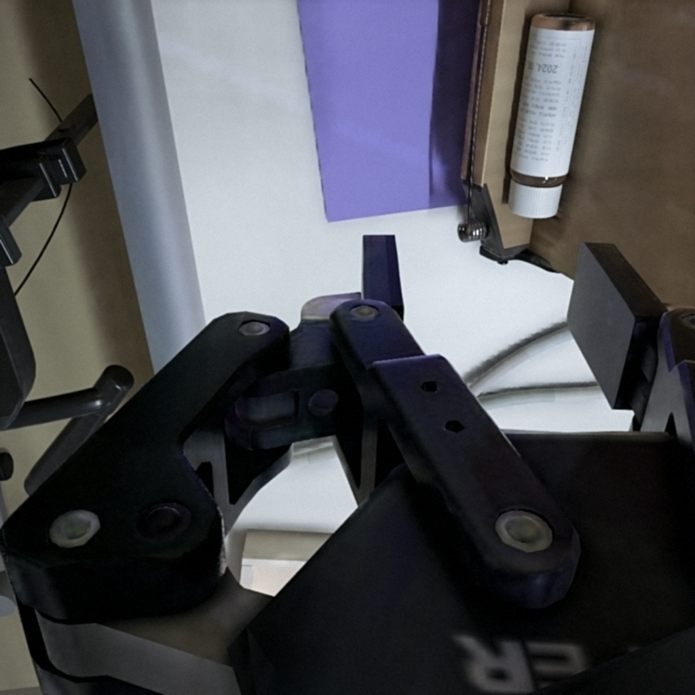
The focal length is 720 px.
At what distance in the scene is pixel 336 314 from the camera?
0.399 feet

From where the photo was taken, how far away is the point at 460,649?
0.224 ft

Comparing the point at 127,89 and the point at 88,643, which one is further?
the point at 127,89

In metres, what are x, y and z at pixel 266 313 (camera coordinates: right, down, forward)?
(-0.043, -0.018, 0.377)

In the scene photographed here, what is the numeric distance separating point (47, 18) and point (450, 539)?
1.054 metres

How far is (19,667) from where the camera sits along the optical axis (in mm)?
1586

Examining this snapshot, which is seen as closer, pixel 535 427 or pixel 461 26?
pixel 461 26

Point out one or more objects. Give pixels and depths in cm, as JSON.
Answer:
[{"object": "grey cable", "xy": [518, 400], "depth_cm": 40.6}, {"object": "small bottle", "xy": [554, 73], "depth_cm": 27.4}]

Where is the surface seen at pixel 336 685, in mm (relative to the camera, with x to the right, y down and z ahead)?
(-1, 31, 65)

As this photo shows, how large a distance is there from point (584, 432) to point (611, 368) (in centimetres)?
4.6

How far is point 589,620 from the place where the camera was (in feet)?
0.235

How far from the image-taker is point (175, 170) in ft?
1.099

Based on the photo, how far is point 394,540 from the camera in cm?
8.1

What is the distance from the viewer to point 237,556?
1.526 feet

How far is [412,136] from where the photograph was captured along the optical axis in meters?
0.333

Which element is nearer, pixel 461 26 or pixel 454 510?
pixel 454 510

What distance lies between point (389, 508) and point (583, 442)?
1.18 inches

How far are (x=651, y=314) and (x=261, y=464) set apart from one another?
0.076 metres
